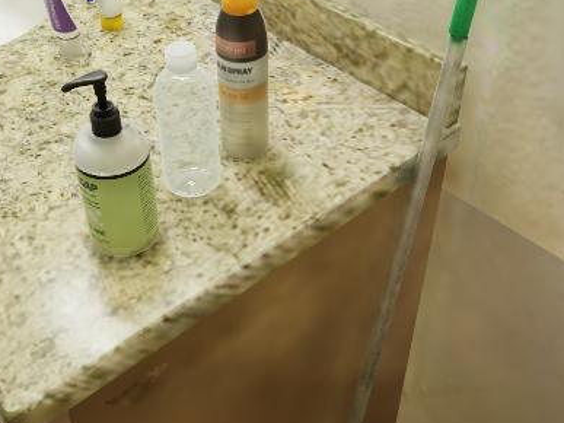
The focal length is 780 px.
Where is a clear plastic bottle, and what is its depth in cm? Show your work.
Location: (191, 110)
Edge pixels: (158, 134), (216, 129)
Apparent size = sqrt((216 - 158)^2 + (134 - 129)^2) = 58 px
Physical size: about 5.6 cm
Distance from the camera = focal length * physical size / apparent size = 780 * 5.6 / 58 = 75.3 cm
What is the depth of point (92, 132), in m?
0.670
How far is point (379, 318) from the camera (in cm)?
95.6
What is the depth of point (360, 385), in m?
1.024
